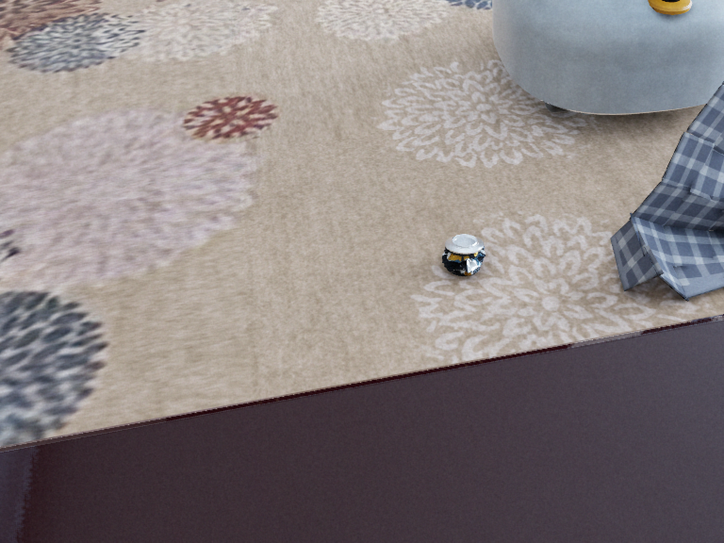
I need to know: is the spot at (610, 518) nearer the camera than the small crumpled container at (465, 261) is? Yes
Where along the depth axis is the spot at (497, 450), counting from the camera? 42.6 cm
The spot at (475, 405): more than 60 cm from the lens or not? No
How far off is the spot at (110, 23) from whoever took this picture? 203.8 cm
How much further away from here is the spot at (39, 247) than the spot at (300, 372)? 25.6 cm
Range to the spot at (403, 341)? 111.2 cm
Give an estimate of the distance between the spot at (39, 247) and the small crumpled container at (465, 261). 76.6 cm
